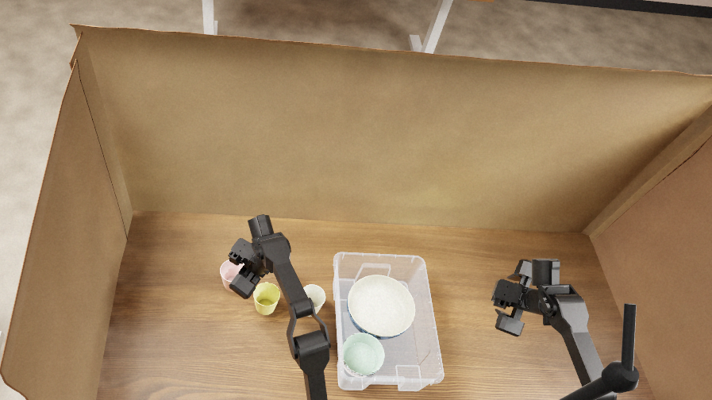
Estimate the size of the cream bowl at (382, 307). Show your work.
Physical size ≈ 20.0 cm
Edge pixels: (357, 281), (405, 330)
Size in the image = sqrt((405 - 357)^2 + (330 - 281)^2) = 69 px
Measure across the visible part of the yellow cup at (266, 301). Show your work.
Physical size ≈ 9.5 cm
Edge pixels: (266, 282), (266, 314)
Size in the image = 314 - 282 = 32 px
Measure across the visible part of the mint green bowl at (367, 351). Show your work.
Physical size ≈ 11.3 cm
Edge pixels: (363, 333), (363, 374)
Size in the image = 374 - 333 = 41 px
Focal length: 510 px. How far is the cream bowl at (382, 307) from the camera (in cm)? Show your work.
Distance = focal length * physical size / size in the image = 510 * 20.0 / 69 = 147.8 cm
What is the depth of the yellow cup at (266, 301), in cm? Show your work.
Distance = focal length * physical size / size in the image = 510 * 9.5 / 32 = 151.4 cm
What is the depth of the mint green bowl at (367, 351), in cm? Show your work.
Distance = focal length * physical size / size in the image = 510 * 11.3 / 41 = 140.6 cm
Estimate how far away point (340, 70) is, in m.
1.212
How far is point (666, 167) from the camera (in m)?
1.495
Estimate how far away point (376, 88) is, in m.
1.258
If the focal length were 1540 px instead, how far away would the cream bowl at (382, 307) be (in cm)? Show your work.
Distance = focal length * physical size / size in the image = 1540 * 20.0 / 69 = 446.4 cm
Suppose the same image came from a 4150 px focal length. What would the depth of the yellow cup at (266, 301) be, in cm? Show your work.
Distance = focal length * physical size / size in the image = 4150 * 9.5 / 32 = 1232.0 cm
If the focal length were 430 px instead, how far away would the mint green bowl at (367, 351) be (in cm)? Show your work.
Distance = focal length * physical size / size in the image = 430 * 11.3 / 41 = 118.5 cm
